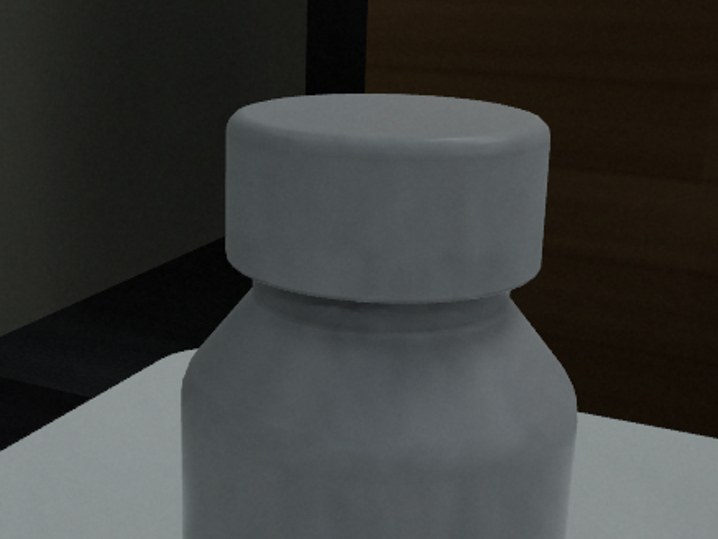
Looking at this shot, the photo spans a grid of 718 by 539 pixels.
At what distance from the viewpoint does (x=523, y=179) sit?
0.114 m

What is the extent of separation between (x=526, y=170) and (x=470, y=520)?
0.112ft

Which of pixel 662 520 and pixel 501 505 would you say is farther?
pixel 662 520

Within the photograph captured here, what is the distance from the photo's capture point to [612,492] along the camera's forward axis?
26.4 cm

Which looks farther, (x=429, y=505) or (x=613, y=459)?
(x=613, y=459)

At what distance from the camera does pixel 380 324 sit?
4.52 inches

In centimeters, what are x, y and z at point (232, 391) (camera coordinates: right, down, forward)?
(-1.3, 1.3, 11.8)

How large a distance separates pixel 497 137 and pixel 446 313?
1.8 cm

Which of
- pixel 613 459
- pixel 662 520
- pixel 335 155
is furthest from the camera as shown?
pixel 613 459

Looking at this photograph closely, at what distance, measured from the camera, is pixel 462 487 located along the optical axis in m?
0.112

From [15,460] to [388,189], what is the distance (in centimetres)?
18.3

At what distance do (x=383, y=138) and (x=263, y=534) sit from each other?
0.135ft

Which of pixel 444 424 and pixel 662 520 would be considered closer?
pixel 444 424

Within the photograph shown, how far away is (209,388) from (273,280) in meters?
0.015

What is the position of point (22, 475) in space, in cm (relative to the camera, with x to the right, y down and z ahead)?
(-7.6, 4.7, 25.6)

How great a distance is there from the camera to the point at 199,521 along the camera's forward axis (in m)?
0.123

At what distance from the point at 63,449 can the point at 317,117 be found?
17.6cm

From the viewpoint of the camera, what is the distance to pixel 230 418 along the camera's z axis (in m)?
0.116

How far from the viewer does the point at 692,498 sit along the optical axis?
10.34 inches

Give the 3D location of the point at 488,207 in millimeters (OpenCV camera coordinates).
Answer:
(12, -6, 112)

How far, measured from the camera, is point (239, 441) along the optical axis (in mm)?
115

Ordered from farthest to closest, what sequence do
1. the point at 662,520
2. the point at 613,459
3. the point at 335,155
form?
1. the point at 613,459
2. the point at 662,520
3. the point at 335,155

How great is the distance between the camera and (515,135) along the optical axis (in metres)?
0.113
